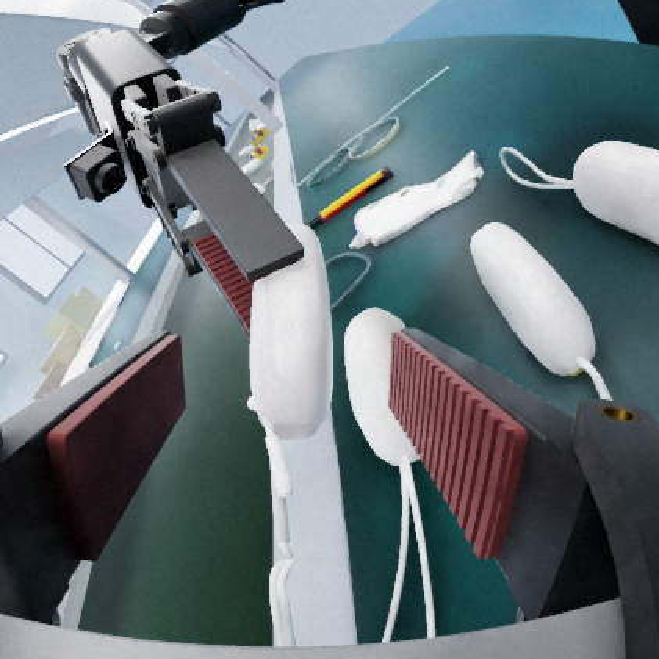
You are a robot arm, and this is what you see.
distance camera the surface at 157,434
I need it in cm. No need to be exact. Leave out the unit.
9
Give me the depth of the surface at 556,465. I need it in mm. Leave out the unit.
47
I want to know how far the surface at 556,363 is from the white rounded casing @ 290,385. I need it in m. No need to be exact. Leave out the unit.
0.10
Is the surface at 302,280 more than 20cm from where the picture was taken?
no
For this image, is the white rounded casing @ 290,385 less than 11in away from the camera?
yes
